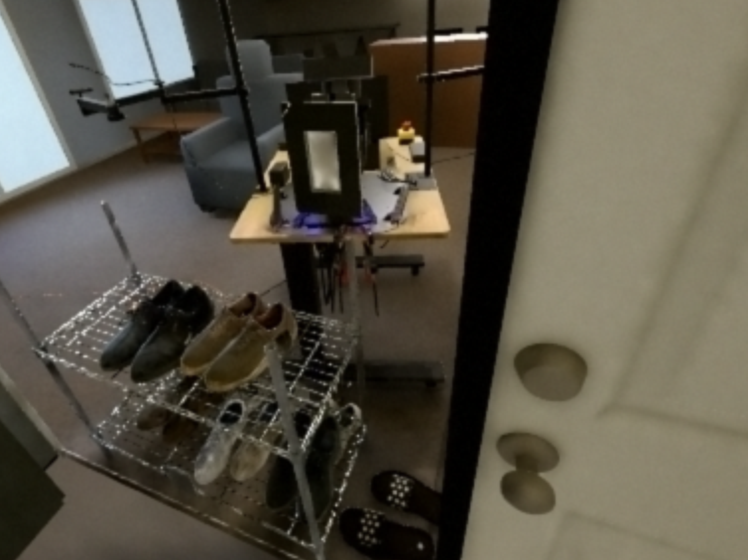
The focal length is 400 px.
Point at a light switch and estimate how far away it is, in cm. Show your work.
Pixel: (338, 163)
Opposite edges: (318, 103), (325, 214)
Apparent size = sqrt((325 - 318)^2 + (214 - 103)^2) = 111 px
Actual size: about 12.0 cm
Depth = focal length * actual size / apparent size = 400 * 12.0 / 111 = 43.2 cm
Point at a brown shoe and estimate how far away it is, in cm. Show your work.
Pixel: (231, 362)
Opposite edges: (206, 383), (293, 318)
Apparent size = sqrt((293 - 206)^2 + (383 - 318)^2) = 109 px
Actual size: about 27.3 cm
Depth = focal length * actual size / apparent size = 400 * 27.3 / 109 = 100.2 cm
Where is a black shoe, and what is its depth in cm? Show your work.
Pixel: (169, 336)
Opposite edges: (138, 382), (206, 293)
Apparent size = sqrt((206 - 138)^2 + (382 - 293)^2) = 112 px
Actual size: about 29.6 cm
Depth = focal length * actual size / apparent size = 400 * 29.6 / 112 = 105.7 cm
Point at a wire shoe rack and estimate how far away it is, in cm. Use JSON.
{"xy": [294, 443], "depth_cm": 82.2}
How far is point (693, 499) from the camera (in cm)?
40.3
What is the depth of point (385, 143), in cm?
182.9
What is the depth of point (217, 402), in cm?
145.3
